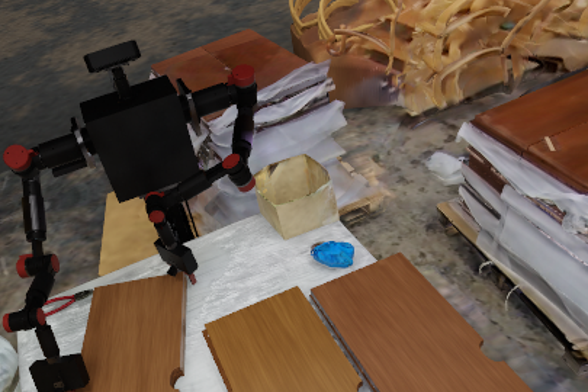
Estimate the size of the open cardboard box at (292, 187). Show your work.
Physical size ~ 28.9 cm
Opposite edges: (282, 159), (309, 231)
Size in pixels = sqrt((309 - 282)**2 + (231 - 159)**2) = 77 px
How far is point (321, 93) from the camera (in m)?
2.509
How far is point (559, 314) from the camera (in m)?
2.162
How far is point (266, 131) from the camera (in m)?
2.515
